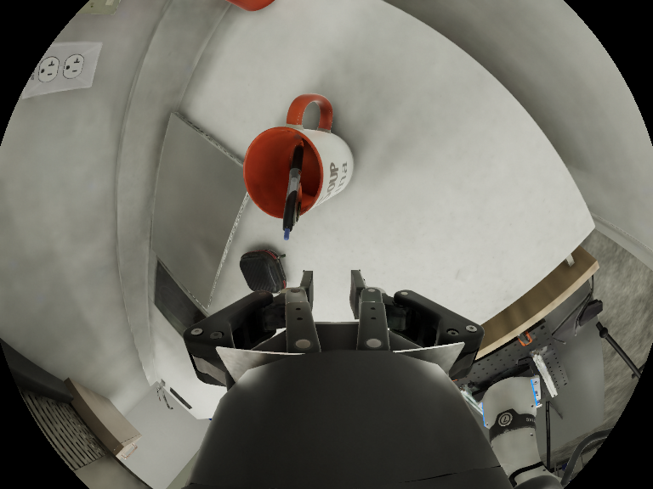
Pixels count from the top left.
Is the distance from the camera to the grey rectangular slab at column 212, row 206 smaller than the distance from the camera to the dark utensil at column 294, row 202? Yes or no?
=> no
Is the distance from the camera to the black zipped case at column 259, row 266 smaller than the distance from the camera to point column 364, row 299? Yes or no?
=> no
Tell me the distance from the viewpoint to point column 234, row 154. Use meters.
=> approximately 0.316 meters
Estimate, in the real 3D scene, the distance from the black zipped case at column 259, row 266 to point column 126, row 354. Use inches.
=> approximately 47.6 inches
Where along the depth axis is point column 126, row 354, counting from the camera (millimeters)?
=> approximately 822 millimeters
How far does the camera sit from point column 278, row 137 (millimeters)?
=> approximately 213 millimeters
